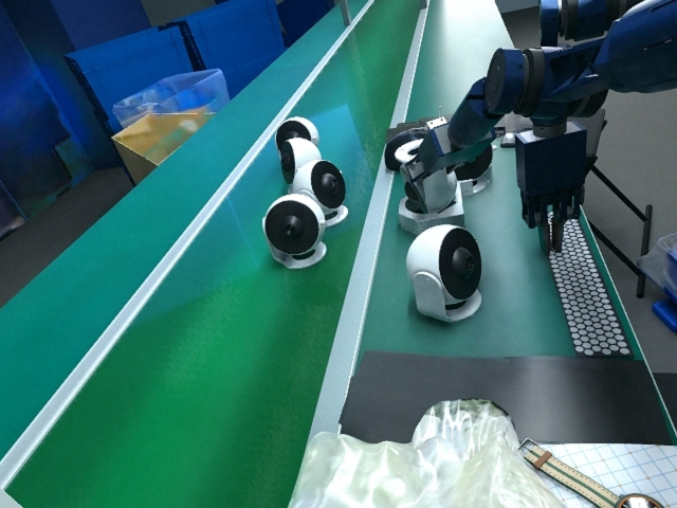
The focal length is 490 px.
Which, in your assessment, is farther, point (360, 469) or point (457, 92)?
point (457, 92)

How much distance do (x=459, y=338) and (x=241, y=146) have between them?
109.3cm

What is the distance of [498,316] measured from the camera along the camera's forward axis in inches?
26.57

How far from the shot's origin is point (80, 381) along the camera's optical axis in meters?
0.775

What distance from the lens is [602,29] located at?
1.811 feet

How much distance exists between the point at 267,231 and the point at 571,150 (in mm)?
504

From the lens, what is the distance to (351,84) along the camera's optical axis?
1822 mm

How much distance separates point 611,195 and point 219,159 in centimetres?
166.3

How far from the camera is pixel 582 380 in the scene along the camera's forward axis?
54.7 cm

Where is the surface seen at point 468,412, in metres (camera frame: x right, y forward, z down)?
(0.134, 0.504, 0.164)

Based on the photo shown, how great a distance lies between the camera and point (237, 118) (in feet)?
5.957

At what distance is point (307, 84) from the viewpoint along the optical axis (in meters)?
1.959

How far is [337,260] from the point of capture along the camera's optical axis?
2.913 feet

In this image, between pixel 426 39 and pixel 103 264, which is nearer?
pixel 103 264

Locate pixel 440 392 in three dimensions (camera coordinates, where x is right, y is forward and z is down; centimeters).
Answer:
(12.3, 58.8, 16.7)

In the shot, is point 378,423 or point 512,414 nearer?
point 512,414

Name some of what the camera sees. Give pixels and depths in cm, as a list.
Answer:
- wristwatch (637,500): 39.7 cm

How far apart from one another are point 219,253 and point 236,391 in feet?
1.303
